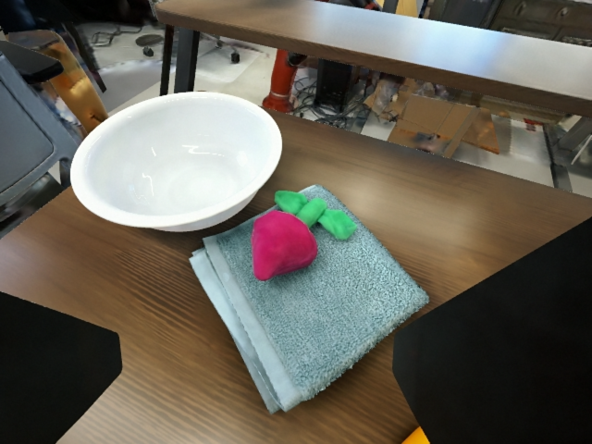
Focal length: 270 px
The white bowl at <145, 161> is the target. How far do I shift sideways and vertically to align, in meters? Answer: left by 0.177, then up by 0.068
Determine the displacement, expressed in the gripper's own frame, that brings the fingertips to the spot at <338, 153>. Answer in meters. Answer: right by 0.071, then up by 0.083, then forward by 0.329
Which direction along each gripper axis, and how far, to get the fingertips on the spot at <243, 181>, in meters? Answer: left by 0.055, then up by 0.043, then forward by 0.276
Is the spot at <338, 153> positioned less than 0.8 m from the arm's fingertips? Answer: yes
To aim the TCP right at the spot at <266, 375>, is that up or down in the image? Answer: down
